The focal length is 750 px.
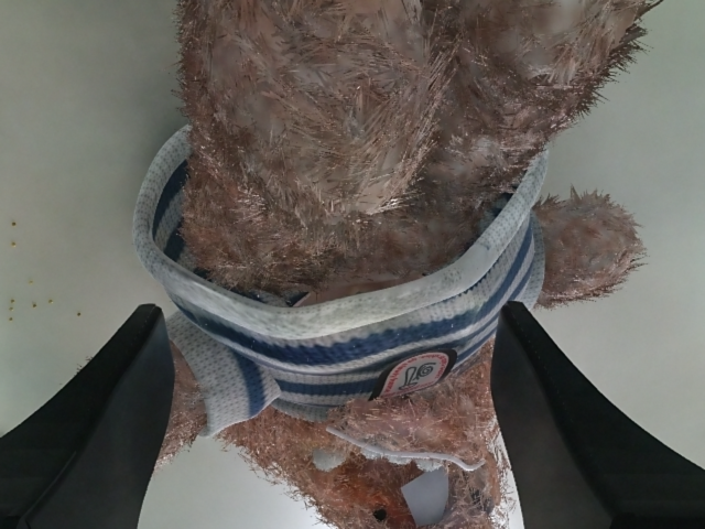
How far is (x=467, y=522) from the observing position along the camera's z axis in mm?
304

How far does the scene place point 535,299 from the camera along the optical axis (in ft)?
0.907

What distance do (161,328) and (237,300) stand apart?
58mm

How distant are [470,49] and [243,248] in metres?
0.076

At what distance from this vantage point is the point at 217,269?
0.692 feet

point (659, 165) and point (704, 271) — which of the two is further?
point (704, 271)

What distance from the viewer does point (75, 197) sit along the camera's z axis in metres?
0.275

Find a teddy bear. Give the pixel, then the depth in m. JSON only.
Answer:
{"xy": [318, 183], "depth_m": 0.123}

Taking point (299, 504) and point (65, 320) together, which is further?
point (299, 504)

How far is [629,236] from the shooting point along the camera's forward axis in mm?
275

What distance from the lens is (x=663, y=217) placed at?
1.170 feet

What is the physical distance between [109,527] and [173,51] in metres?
0.162

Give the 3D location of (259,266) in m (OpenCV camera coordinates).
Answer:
(-0.025, 0.000, 0.197)

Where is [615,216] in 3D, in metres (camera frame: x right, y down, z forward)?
(0.097, -0.018, 0.276)

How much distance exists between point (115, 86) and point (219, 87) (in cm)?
13.9

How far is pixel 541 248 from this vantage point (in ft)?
0.883

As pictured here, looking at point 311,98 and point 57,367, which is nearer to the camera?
point 311,98

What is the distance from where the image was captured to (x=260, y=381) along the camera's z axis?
24.9 centimetres
